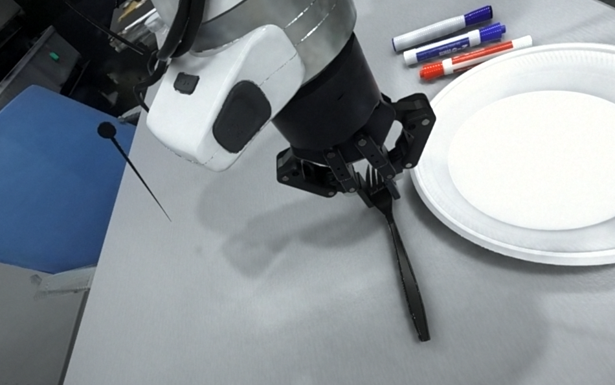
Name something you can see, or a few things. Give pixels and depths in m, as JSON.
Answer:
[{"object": "black plastic fork", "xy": [384, 205], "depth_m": 0.310}, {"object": "white marker", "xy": [442, 28], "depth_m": 0.413}]

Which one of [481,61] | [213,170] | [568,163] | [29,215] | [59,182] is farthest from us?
[59,182]

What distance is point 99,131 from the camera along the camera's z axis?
0.190 metres

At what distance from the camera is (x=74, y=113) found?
88.4 cm

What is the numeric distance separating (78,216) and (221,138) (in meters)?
0.875

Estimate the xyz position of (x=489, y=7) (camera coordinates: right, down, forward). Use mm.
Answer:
(232, -235, 387)

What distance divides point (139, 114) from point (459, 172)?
3.041ft

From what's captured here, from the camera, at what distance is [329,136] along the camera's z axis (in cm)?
19.6

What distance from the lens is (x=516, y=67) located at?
1.030 ft

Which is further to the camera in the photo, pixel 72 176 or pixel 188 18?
pixel 72 176

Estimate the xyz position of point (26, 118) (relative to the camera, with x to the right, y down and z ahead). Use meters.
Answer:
(-0.693, -0.184, 0.816)

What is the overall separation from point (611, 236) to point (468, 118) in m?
0.168

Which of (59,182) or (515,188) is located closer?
(515,188)

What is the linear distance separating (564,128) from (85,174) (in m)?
1.010

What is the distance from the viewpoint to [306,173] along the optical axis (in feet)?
0.946

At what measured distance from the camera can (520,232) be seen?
249mm

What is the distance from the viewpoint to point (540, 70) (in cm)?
30.6

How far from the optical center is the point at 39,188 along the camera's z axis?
2.605ft
